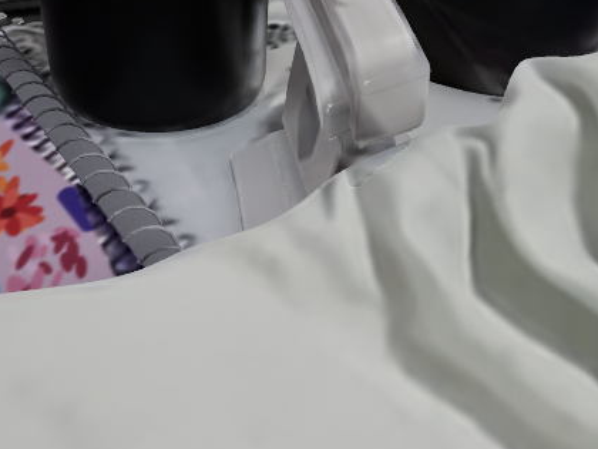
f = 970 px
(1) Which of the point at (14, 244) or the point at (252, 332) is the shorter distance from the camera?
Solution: the point at (252, 332)
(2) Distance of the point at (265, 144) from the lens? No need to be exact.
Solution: 31 cm
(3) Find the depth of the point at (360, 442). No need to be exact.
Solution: 20 cm
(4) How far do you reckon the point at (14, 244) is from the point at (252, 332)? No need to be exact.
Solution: 8 cm
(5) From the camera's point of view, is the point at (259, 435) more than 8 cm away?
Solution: yes
